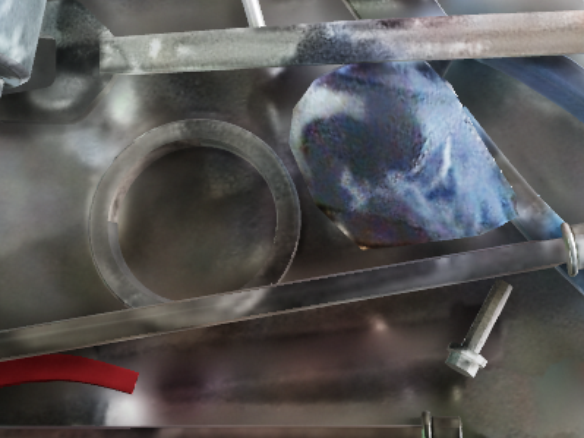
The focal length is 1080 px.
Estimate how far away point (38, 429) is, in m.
0.311
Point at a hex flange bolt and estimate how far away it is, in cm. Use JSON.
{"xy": [499, 290], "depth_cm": 32.5}
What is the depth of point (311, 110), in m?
0.320
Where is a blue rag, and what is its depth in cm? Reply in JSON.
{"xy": [407, 176], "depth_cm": 31.2}
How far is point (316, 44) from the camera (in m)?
0.322
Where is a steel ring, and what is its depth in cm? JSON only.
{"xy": [173, 141], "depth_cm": 32.6}
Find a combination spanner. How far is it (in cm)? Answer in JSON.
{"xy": [88, 40], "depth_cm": 33.0}
